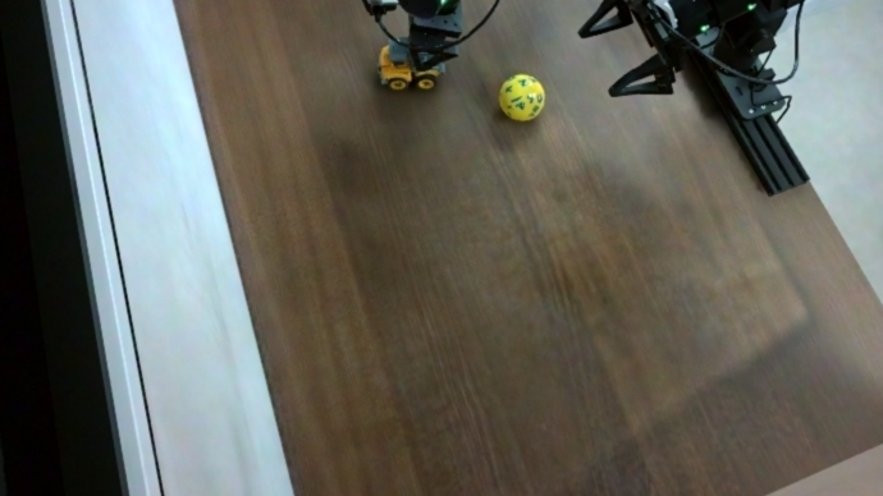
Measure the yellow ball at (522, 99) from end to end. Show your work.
Real size ≈ 6.4 cm
Opposite edges: (522, 75), (522, 120)
Apparent size = 120 − 75 = 45 px
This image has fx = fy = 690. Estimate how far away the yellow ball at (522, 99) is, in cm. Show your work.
Distance = focal length × real size / apparent size = 690 × 6.4 / 45 = 98.1 cm
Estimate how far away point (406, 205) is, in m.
0.99
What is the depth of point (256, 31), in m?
1.09
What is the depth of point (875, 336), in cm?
91.8
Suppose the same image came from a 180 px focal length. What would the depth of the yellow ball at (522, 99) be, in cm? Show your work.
Distance = focal length × real size / apparent size = 180 × 6.4 / 45 = 25.6 cm
